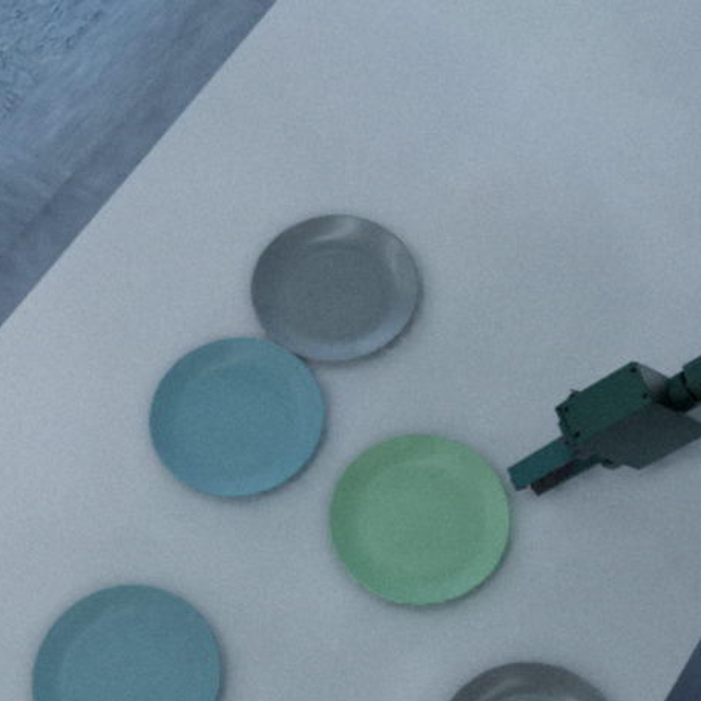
[request] Distance from the green plate at (459,514) to the teal plate at (146,668)? I need it in metres. Reply in plain English.
[reply] Straight-line distance, the teal plate at (146,668) to the green plate at (459,514): 0.35 m.
[request] Give me the range from the camera to the teal plate at (146,668). I need it in metres. Reply in plain English.
[reply] In camera coordinates, the teal plate at (146,668) has a depth of 1.33 m.
[request] What's the minimum gripper opening that fits around the green plate at (459,514)? I need it in metres. Reply in plain English.
[reply] The real-world width of the green plate at (459,514) is close to 0.18 m.
